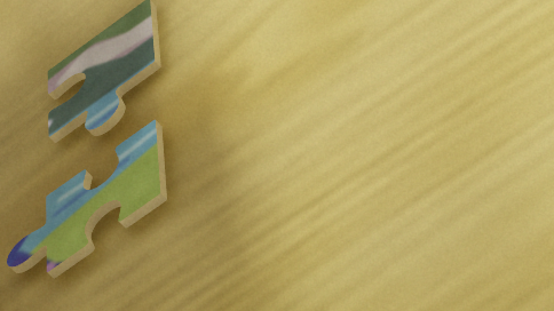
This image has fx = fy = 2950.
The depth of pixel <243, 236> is 21.8 in.
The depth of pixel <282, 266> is 21.1 in.
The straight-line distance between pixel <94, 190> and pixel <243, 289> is 2.7 in.
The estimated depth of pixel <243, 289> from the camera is 21.3 in.
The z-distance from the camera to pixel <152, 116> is 24.1 in.
